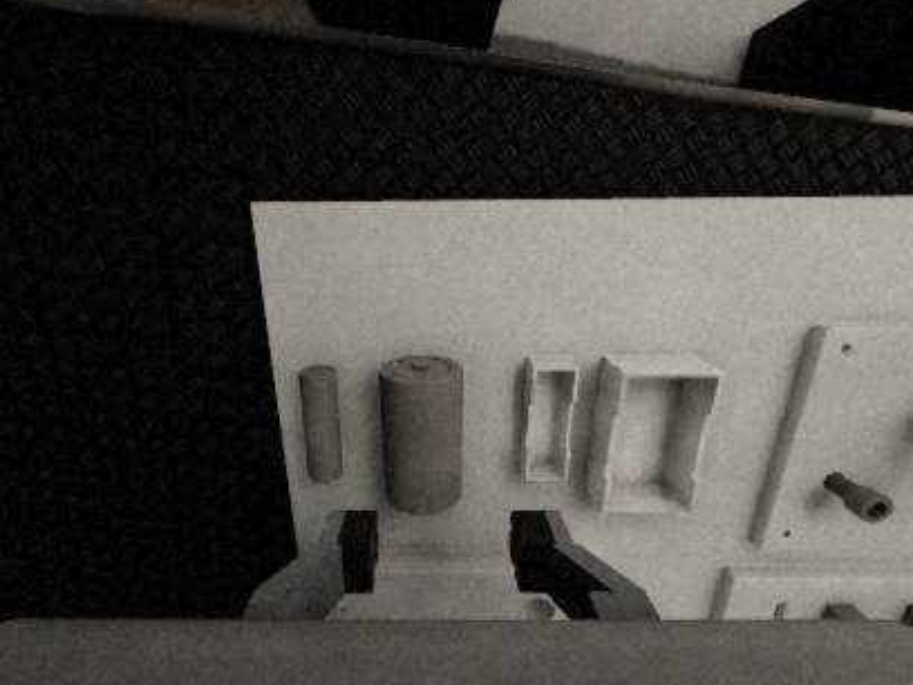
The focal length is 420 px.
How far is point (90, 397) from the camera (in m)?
0.198
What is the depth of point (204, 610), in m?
0.239
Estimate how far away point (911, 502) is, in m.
0.189
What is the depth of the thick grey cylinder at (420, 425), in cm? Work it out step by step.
Physical span ≈ 6.3 cm
Endpoints: (420, 355), (420, 514)
Span in the image = 514 - 355 = 159 px
Depth = focal length * physical span / span in the image = 420 * 6.3 / 159 = 16.6 cm
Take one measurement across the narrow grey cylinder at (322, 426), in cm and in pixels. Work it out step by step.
Physical span ≈ 5.3 cm
Endpoints: (316, 365), (328, 483)
Span in the image = sqrt((328 - 316)^2 + (483 - 365)^2) = 119 px
